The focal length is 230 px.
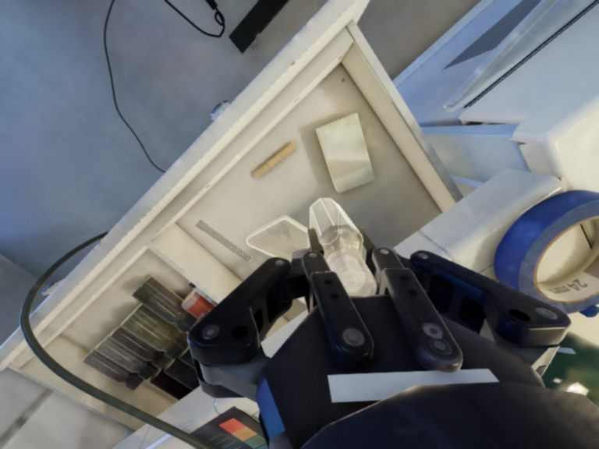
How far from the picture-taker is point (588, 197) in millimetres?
179

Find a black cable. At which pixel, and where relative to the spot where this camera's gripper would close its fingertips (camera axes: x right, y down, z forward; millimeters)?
[75,380], offset (-276, 164, 89)

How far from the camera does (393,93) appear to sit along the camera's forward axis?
26.3 centimetres

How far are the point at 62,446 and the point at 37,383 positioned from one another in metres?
0.117

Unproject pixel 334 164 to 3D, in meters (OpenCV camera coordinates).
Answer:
(0.050, -0.085, 0.330)

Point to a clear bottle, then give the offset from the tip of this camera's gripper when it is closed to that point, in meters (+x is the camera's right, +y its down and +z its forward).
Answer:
(329, 235), offset (-0.007, -0.005, -0.032)

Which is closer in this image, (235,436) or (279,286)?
(279,286)

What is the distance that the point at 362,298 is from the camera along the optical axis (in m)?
0.097

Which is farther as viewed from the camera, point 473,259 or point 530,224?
point 473,259

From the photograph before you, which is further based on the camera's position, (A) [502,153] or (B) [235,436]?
(B) [235,436]

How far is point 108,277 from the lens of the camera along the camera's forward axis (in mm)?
336

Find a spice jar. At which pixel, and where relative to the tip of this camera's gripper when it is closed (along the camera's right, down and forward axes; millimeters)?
(164,309), offset (-256, 135, 227)

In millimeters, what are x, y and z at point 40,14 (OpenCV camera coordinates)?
(-977, -795, 881)

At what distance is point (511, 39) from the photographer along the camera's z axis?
303 mm

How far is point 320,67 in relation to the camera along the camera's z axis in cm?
25.2

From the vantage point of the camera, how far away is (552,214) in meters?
0.182

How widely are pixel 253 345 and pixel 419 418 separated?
55 millimetres

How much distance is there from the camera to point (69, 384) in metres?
0.427

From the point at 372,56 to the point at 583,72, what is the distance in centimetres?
17.7

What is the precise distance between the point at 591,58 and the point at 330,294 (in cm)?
31.4

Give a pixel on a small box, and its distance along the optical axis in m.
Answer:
[349,153], 0.325 m
